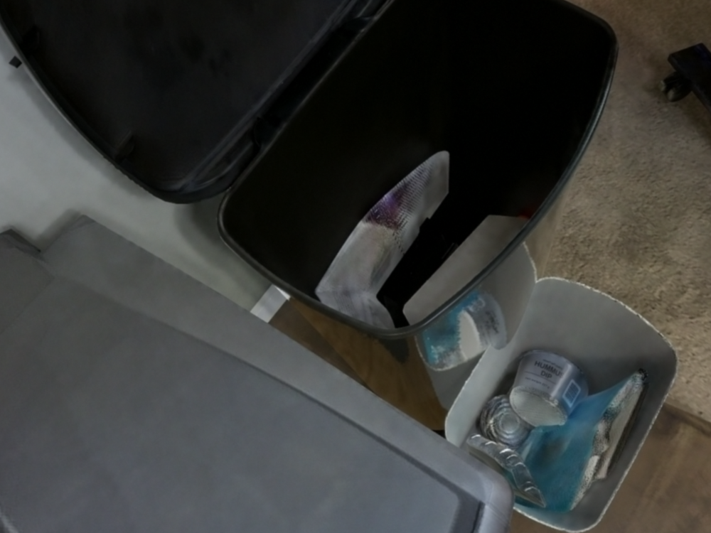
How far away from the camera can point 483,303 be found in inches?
23.45

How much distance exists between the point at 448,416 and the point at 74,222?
0.449 metres

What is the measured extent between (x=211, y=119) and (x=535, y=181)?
470mm

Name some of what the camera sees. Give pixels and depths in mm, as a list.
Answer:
- plastic tub (549,388): 913 mm
- blue plastic trash (592,453): 787 mm

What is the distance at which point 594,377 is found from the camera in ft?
3.068

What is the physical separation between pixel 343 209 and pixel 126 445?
0.420 m

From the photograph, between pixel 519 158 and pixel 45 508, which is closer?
pixel 45 508

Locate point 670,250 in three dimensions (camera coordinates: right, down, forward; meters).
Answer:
(0.558, -0.028, 1.131)

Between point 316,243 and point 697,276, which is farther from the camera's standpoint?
point 697,276

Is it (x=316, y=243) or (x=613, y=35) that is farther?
(x=316, y=243)

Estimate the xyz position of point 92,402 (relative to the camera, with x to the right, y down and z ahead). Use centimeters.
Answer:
(-19.1, 9.9, 46.5)

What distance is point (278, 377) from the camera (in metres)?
0.464

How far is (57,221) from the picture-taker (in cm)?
68.1

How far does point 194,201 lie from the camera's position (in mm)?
598

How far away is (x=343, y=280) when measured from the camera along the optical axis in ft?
2.821

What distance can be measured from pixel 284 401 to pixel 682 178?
3.361 feet

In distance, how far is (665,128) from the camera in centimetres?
124.9

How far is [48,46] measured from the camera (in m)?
0.470
